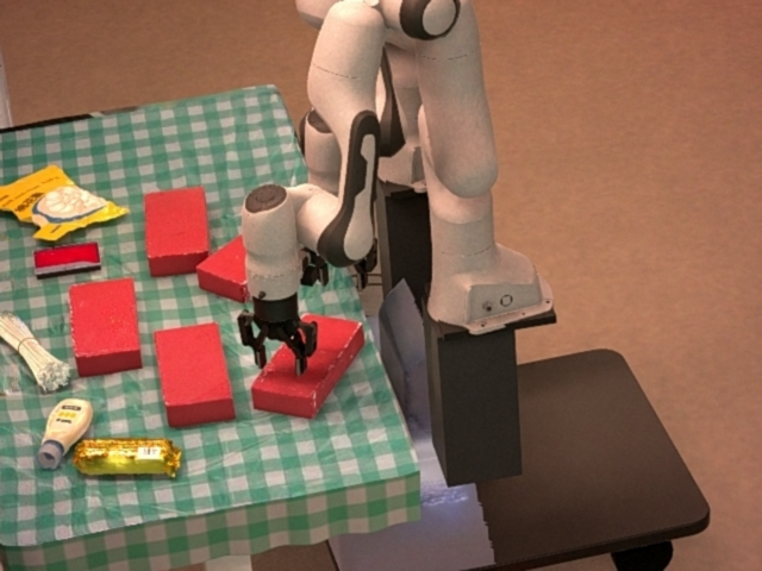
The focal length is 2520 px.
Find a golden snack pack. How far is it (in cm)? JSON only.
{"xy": [112, 460], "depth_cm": 412.6}
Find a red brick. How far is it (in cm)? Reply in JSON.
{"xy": [186, 395], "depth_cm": 424.7}
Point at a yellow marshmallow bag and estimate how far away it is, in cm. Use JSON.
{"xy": [64, 199], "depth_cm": 481.9}
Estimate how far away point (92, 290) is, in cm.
454.4
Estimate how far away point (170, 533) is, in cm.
406.5
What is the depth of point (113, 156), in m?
5.04
